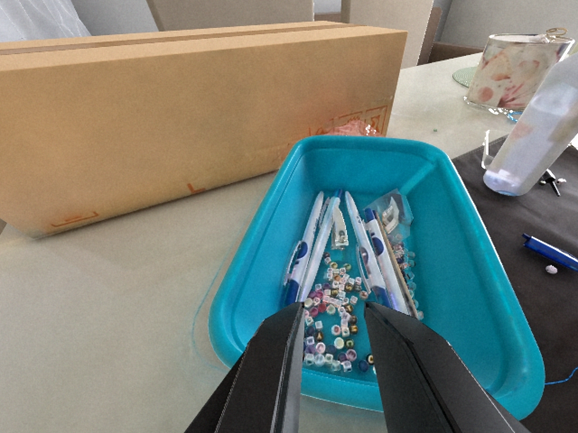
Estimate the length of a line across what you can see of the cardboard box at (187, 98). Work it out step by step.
Actual span ≈ 22.8 cm
Edge pixels: (183, 29), (193, 192)
Span in the image = √((193 − 183)² + (192 − 29)²) = 163 px
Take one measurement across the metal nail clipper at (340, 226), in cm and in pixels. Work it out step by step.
Actual span ≈ 3.9 cm
Edge pixels: (340, 210), (340, 249)
Span in the image = 249 − 210 = 39 px
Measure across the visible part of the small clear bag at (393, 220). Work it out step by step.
Actual span ≈ 5.3 cm
Edge pixels: (378, 197), (405, 238)
Span in the image = √((405 − 378)² + (238 − 197)²) = 49 px
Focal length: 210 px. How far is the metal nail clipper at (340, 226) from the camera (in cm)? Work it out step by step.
Distance from the camera = focal length × actual span / span in the image = 210 × 3.9 / 39 = 21.0 cm
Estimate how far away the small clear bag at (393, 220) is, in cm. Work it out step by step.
Distance from the camera = focal length × actual span / span in the image = 210 × 5.3 / 49 = 22.7 cm
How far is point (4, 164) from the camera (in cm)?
18.5
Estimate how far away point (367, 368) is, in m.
0.136
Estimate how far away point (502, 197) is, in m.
0.262
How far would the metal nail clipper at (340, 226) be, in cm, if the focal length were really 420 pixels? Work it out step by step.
Distance from the camera = focal length × actual span / span in the image = 420 × 3.9 / 39 = 42.0 cm
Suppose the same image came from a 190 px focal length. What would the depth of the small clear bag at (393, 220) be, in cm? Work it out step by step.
Distance from the camera = focal length × actual span / span in the image = 190 × 5.3 / 49 = 20.6 cm
